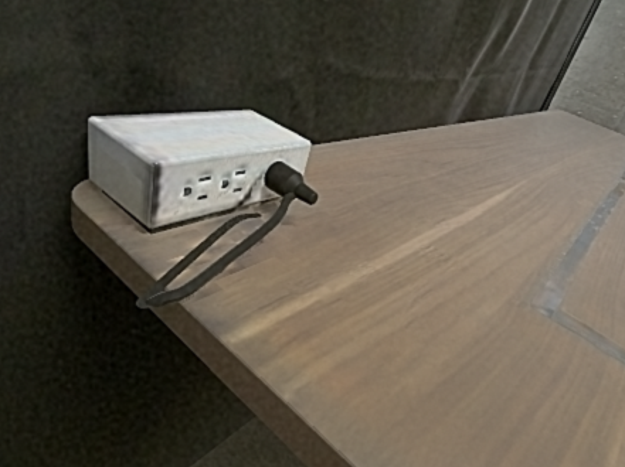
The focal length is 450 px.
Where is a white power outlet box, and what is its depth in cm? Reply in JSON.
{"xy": [179, 177], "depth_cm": 26.3}
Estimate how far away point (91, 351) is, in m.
0.380
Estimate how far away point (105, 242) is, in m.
0.267
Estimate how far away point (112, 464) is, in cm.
50.0
